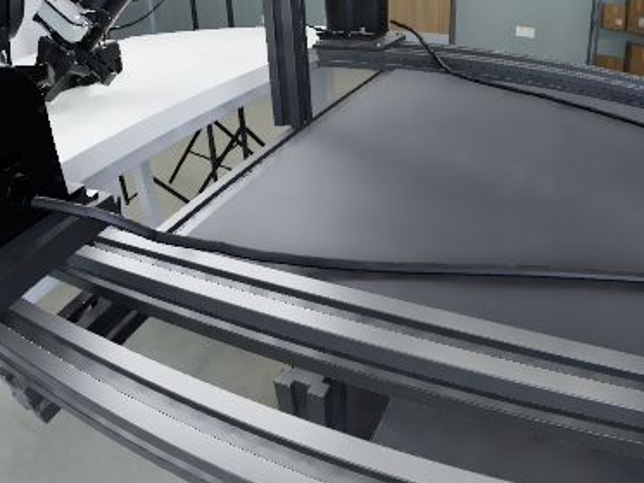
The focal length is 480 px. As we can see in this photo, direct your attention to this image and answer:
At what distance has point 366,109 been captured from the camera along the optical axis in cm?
49.5

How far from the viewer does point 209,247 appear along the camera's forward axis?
0.818ft

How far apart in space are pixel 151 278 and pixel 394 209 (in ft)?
0.542

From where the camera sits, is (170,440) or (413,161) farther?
(413,161)

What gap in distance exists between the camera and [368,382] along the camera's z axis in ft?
0.648

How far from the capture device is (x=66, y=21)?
45.2 centimetres

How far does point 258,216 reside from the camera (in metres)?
0.319

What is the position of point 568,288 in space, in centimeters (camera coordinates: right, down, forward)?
(13.6, 2.5, 23.8)

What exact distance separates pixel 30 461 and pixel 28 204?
1007 mm

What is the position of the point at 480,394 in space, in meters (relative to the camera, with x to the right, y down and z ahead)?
(0.065, 0.062, 0.180)

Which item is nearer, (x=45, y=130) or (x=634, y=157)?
(x=45, y=130)

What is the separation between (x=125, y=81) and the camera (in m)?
0.614

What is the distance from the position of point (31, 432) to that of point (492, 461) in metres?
1.079

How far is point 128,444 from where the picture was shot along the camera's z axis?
17.2 centimetres

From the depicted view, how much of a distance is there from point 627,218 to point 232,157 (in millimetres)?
2139

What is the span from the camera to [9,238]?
0.669ft

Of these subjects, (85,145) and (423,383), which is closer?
(423,383)
